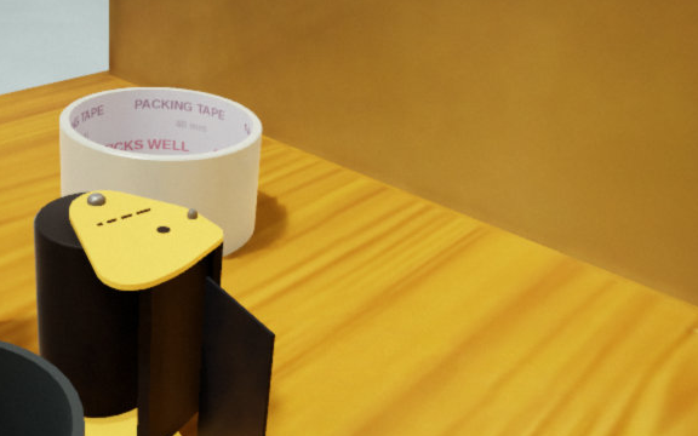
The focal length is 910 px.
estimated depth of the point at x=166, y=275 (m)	0.234
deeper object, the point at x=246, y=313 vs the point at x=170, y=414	point at x=170, y=414
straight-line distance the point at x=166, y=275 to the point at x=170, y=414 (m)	0.055
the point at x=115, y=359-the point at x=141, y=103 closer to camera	point at x=115, y=359
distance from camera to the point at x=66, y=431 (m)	0.208
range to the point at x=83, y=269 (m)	0.252
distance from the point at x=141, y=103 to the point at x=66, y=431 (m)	0.233
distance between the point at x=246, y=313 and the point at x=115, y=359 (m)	0.059
